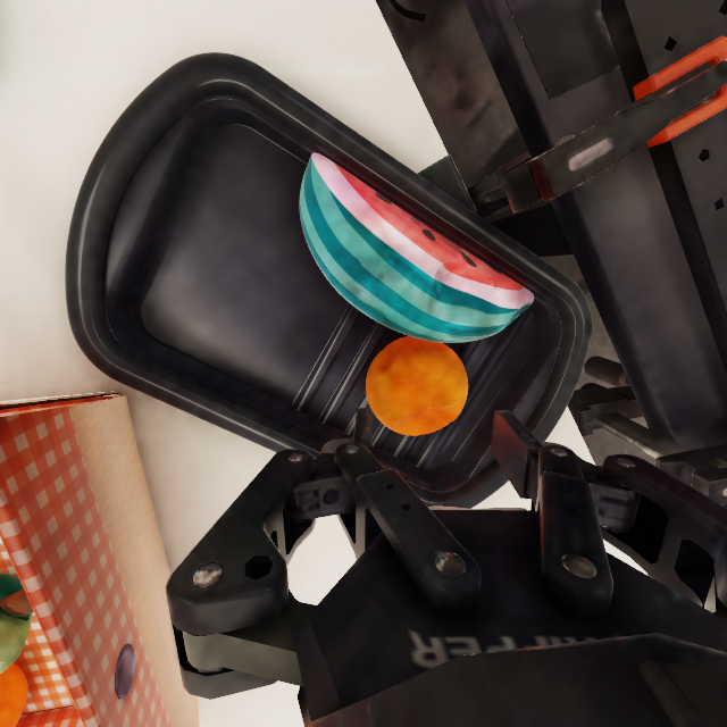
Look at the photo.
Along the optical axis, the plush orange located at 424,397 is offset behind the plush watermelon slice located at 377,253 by 2.6 cm.
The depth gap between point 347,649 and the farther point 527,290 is 12.3 cm.
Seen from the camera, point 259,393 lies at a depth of 20.6 cm.
